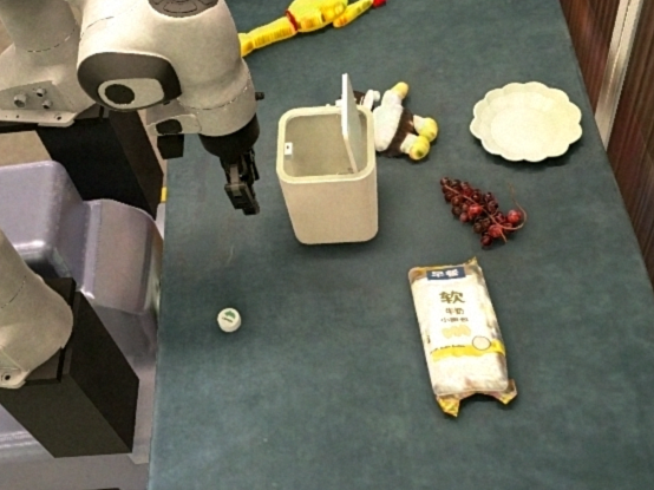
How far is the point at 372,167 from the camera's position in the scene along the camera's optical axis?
3.949 feet

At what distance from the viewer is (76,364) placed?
1.293 metres

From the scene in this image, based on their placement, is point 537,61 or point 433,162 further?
point 537,61

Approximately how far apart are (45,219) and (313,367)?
520 millimetres

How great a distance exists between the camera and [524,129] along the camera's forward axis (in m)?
1.417

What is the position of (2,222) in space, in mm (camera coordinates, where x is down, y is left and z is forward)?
(-36, 524, 1408)

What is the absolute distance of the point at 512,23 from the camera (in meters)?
1.563

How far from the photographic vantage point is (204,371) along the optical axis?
123.7 centimetres

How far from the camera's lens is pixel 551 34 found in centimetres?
153.6

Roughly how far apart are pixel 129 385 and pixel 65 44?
0.593 metres

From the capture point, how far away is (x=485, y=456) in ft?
3.690

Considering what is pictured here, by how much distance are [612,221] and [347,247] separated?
39.6cm

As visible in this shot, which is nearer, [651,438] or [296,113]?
[651,438]

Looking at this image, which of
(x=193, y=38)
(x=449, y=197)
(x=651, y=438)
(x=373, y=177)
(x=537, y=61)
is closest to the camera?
(x=193, y=38)

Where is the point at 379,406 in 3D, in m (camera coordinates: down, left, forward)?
(0.218, -0.071, 1.179)

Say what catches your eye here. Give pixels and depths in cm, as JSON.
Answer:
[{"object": "dark red grapes", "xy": [483, 227], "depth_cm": 130.7}, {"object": "yellow rubber chicken", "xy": [324, 6], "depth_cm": 156.5}, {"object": "white bin", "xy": [328, 158], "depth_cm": 136.8}, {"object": "white flower-shaped plate", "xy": [534, 126], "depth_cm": 141.8}]

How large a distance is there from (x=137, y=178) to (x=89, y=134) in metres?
0.150

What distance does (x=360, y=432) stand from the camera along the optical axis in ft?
3.809
